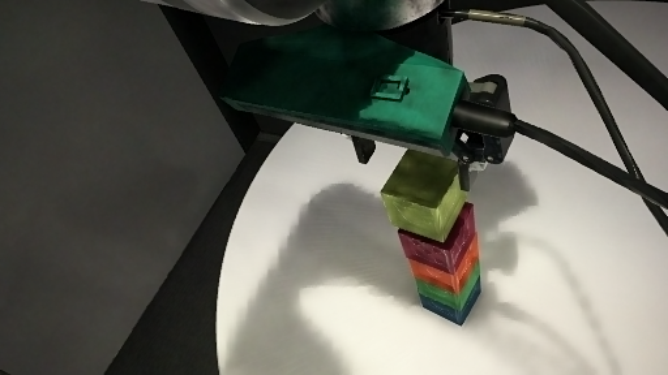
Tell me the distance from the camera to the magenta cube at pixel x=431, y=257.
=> About 0.503 metres.
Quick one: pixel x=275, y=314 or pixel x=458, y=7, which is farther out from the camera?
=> I'd go with pixel x=458, y=7.
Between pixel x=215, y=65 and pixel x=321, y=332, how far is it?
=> I get 1.291 metres.
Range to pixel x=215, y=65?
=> That's 1.756 metres.
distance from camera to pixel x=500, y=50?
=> Maybe 0.918 metres.
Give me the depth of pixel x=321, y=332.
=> Depth: 0.678 metres.
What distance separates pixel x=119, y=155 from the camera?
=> I'd say 1.460 metres.
